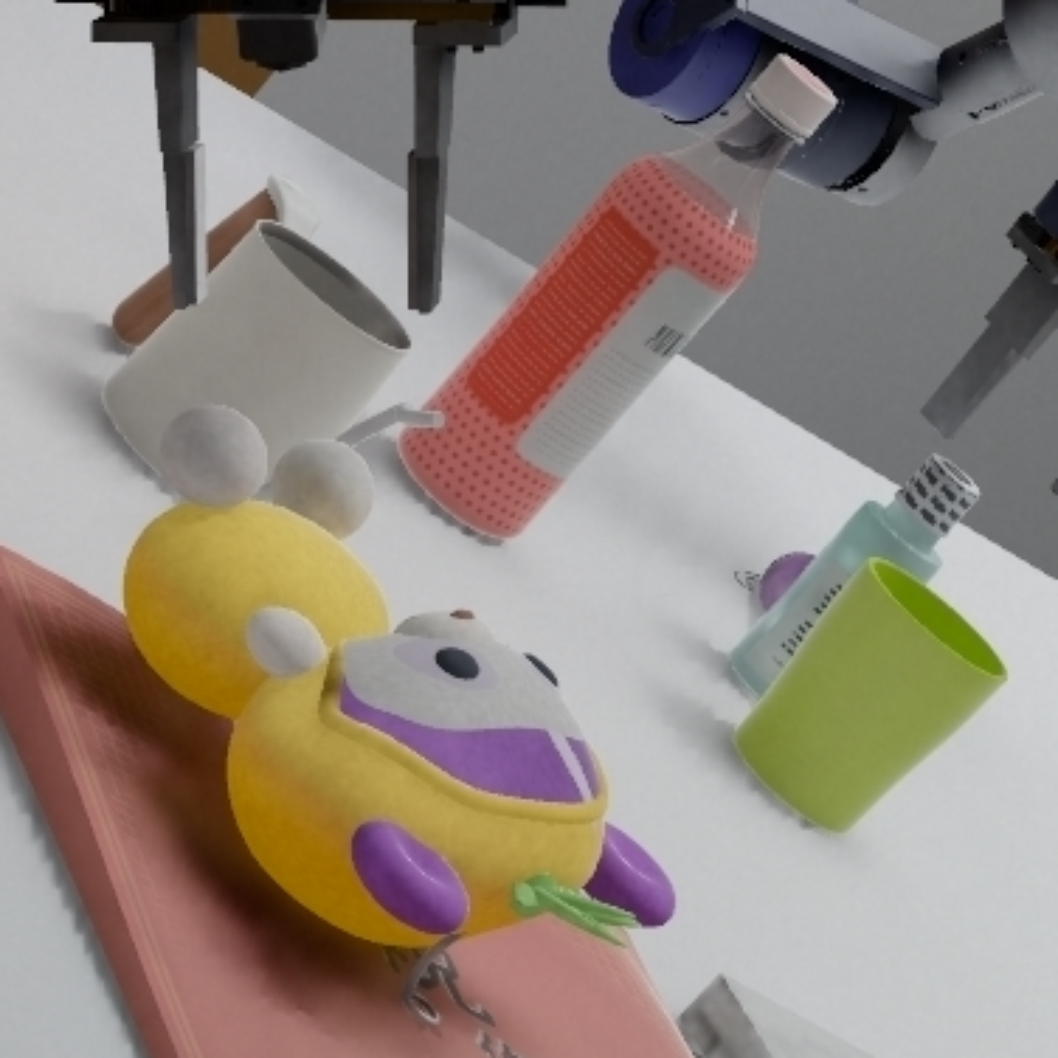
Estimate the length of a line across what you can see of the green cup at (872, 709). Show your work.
Actual size ≈ 6.5 cm
Opposite edges: (804, 641), (922, 759)
Apparent size = sqrt((922 - 804)^2 + (759 - 641)^2) = 167 px
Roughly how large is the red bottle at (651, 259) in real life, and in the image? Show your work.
Actual size ≈ 20.0 cm
Opposite edges: (439, 503), (776, 117)
Apparent size = sqrt((776 - 439)^2 + (503 - 117)^2) = 512 px
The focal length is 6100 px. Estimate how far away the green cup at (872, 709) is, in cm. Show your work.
Depth = focal length * actual size / apparent size = 6100 * 6.5 / 167 = 237.4 cm
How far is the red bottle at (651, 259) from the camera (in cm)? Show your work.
Depth = focal length * actual size / apparent size = 6100 * 20.0 / 512 = 238.3 cm
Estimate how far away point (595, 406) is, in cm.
238.0
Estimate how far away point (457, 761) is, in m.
1.800
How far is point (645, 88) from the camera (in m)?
2.752
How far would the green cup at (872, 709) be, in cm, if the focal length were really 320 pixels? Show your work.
Depth = focal length * actual size / apparent size = 320 * 6.5 / 167 = 12.5 cm
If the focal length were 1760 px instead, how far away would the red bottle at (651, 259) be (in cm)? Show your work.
Depth = focal length * actual size / apparent size = 1760 * 20.0 / 512 = 68.8 cm
